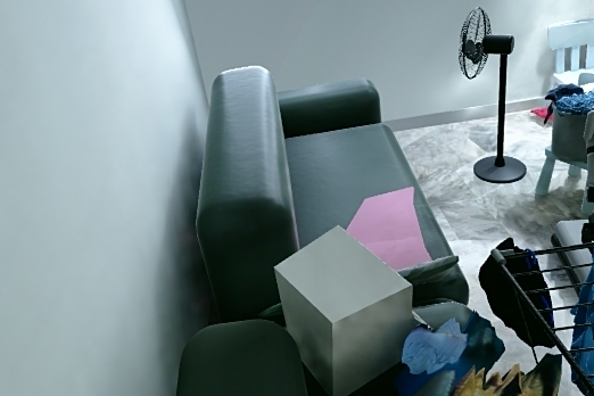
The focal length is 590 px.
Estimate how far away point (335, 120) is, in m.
3.634
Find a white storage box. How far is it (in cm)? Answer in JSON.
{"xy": [329, 295], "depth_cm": 167.7}
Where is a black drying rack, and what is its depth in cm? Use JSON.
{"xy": [501, 262], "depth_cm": 182.3}
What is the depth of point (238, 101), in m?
3.011
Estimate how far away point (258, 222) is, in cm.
216.2
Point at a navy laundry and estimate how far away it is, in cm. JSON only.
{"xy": [554, 96], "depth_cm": 310.0}
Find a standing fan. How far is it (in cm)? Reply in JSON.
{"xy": [487, 165], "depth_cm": 370.0}
